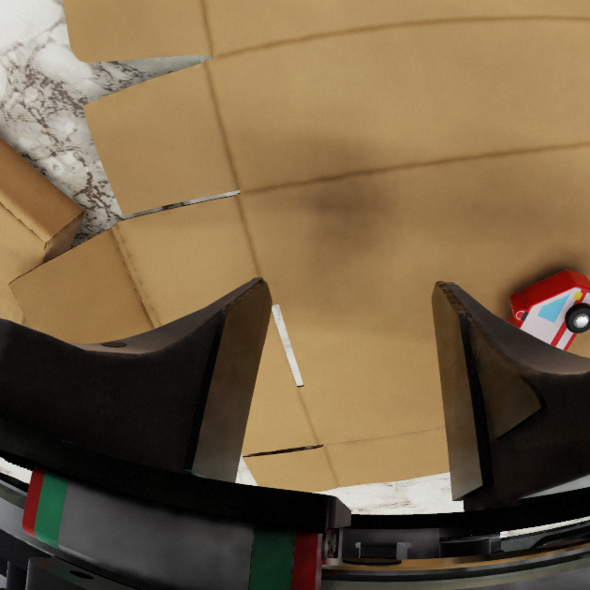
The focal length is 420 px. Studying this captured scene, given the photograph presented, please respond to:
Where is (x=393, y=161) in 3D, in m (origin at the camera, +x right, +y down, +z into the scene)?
(0.041, -0.055, 0.162)

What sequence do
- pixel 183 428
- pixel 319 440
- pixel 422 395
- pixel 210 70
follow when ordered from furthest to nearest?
pixel 319 440 → pixel 422 395 → pixel 210 70 → pixel 183 428

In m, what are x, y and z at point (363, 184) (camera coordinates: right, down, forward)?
(0.029, -0.047, 0.169)

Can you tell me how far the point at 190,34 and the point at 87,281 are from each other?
4.72 inches

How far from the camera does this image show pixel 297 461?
0.284 m

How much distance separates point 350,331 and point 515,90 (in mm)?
142

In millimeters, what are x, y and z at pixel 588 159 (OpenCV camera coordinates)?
(136, -60, 151)

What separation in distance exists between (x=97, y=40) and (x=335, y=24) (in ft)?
0.313

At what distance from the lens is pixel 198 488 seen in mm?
32

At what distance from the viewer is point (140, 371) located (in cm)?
7.5

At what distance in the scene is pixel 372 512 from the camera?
338 mm

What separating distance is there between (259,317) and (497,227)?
11.7cm

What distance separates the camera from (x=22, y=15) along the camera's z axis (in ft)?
0.442

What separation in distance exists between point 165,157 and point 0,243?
0.310ft

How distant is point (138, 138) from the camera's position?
0.522 ft

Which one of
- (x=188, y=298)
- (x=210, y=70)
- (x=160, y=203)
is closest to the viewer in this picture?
(x=210, y=70)

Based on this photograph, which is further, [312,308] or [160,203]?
[312,308]

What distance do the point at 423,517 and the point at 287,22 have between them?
0.157 meters

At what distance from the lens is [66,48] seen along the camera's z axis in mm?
144

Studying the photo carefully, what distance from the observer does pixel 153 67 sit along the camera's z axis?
0.488 feet

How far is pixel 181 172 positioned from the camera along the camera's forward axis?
170mm

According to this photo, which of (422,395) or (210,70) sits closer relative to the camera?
(210,70)

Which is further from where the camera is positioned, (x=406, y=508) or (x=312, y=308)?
(x=406, y=508)
